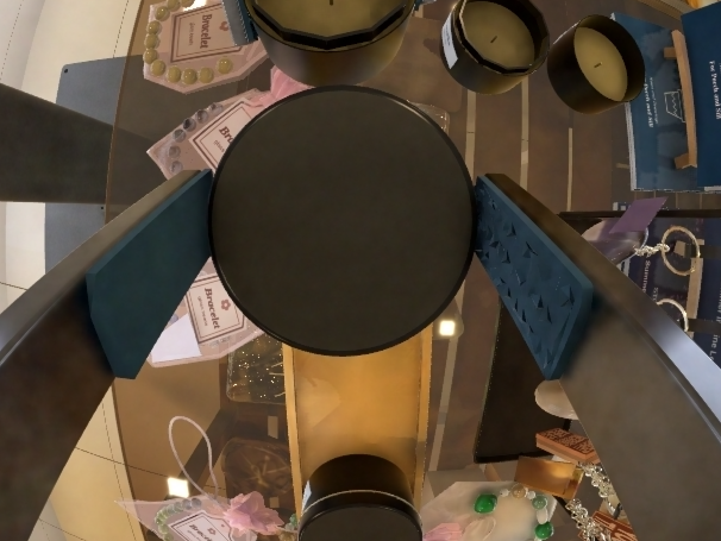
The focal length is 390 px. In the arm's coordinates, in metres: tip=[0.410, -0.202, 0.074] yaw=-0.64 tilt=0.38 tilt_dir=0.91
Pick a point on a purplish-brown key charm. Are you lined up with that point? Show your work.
Purplish-brown key charm: at (614, 244)
Spot straight below the gripper: (344, 209)
Gap right in the image ~ 0.133 m
Gap up in the image ~ -0.014 m
Image right, in the arm's axes = (cos(yaw), sin(yaw)) = (cos(-0.64), sin(-0.64)) = (0.802, -0.597)
Image up, in the arm's axes = (-sin(yaw), cos(yaw)) = (0.597, 0.802)
Move = gap right * image right + gap up * image up = 0.133 * (0.802, -0.597) + (-0.014) * (0.597, 0.802) = (0.098, -0.091) m
Goal = tip + move = (0.410, -0.202) + (0.098, -0.091) = (0.508, -0.293) m
Length of the move = sqrt(0.098**2 + (-0.091)**2) = 0.134 m
Lined up (within 0.02 m)? 0.134 >= 0.02, so no
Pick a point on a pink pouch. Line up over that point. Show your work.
Pink pouch: at (187, 528)
Spot straight below the gripper: (344, 209)
Gap right in the image ~ -0.128 m
Gap up in the image ~ -0.260 m
Image right, in the arm's axes = (cos(yaw), sin(yaw)) = (cos(-0.64), sin(-0.64)) = (0.802, -0.597)
Image up, in the arm's axes = (-sin(yaw), cos(yaw)) = (0.597, 0.802)
Move = gap right * image right + gap up * image up = -0.128 * (0.802, -0.597) + (-0.260) * (0.597, 0.802) = (-0.258, -0.132) m
Goal = tip + move = (0.410, -0.202) + (-0.258, -0.132) = (0.152, -0.334) m
Length of the move = sqrt((-0.258)**2 + (-0.132)**2) = 0.290 m
Lined up to begin with (within 0.02 m)? 0.290 >= 0.02, so no
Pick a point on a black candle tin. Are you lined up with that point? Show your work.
Black candle tin: at (503, 46)
Spot straight below the gripper: (344, 209)
Gap right in the image ~ 0.101 m
Gap up in the image ~ 0.109 m
Image right, in the arm's axes = (cos(yaw), sin(yaw)) = (cos(-0.64), sin(-0.64)) = (0.802, -0.597)
Image up, in the arm's axes = (-sin(yaw), cos(yaw)) = (0.597, 0.802)
Move = gap right * image right + gap up * image up = 0.101 * (0.802, -0.597) + 0.109 * (0.597, 0.802) = (0.146, 0.027) m
Goal = tip + move = (0.410, -0.202) + (0.146, 0.027) = (0.556, -0.175) m
Length of the move = sqrt(0.146**2 + 0.027**2) = 0.148 m
Lined up (within 0.02 m)? 0.148 >= 0.02, so no
